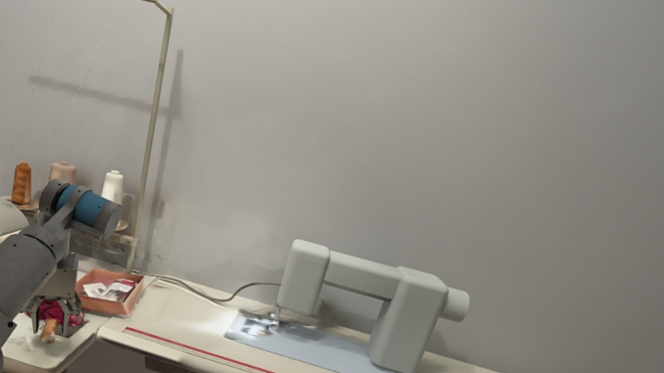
more distant: the spot at (64,262) or the spot at (94,208)	the spot at (64,262)
more distant: the spot at (55,303) or the spot at (120,180)	the spot at (120,180)
more distant: the spot at (60,228) or the thread stand seen at (160,72)	the thread stand seen at (160,72)
distance camera to the spot at (279,340)	97 cm
camera-to-spot at (66,169) distance	98 cm
Euclidean distance the thread stand seen at (160,72) to the spot at (94,208)	60 cm
the spot at (64,262) to the spot at (66,169) dist	51 cm
